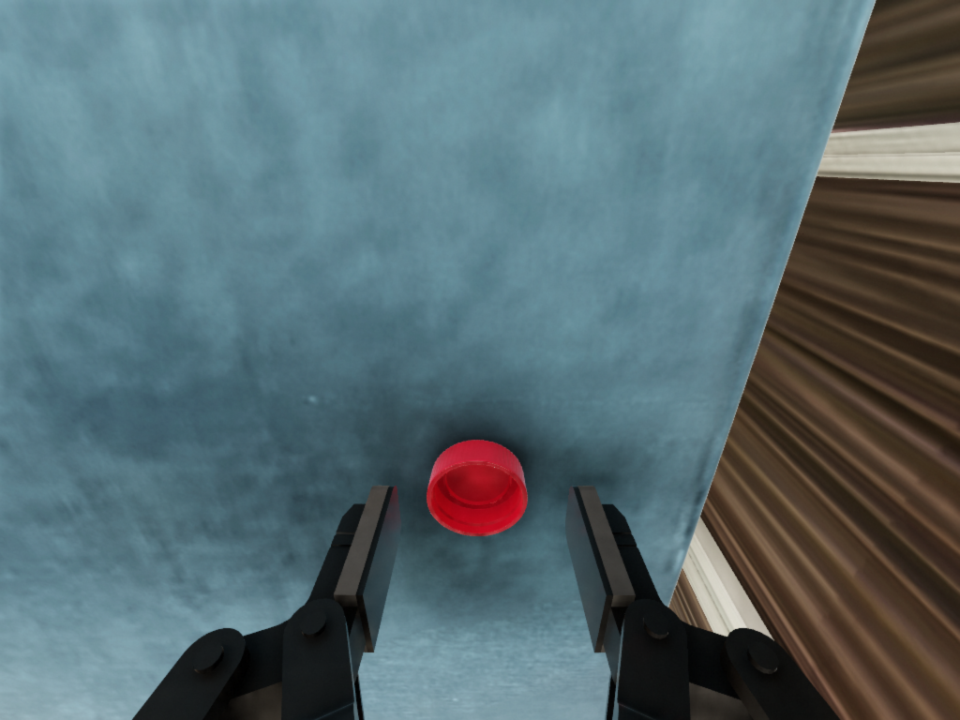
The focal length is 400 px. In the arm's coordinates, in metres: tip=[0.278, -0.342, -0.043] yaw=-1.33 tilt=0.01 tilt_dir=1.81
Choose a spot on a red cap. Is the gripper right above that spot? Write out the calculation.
Red cap: pixel (478, 471)
Where the gripper would land: (483, 477)
Error right in the picture ≈ -0.002 m
Error up in the picture ≈ 0.003 m
Picture right, in the arm's axes = (cos(yaw), sin(yaw)) = (cos(-1.33), sin(-1.33)) = (0.238, -0.971)
Picture up, in the arm's axes = (-sin(yaw), cos(yaw)) = (0.971, 0.238)
Move = error right · picture right + error up · picture up = -0.002 · (0.238, -0.971) + 0.003 · (0.971, 0.238) = (0.002, 0.003) m
New position = tip + move = (0.278, -0.342) + (0.002, 0.003) = (0.280, -0.339) m
Length of the move = √(0.002² + 0.003²) = 0.004 m
Lined up (within 0.02 m)? 0.004 < 0.02, so yes
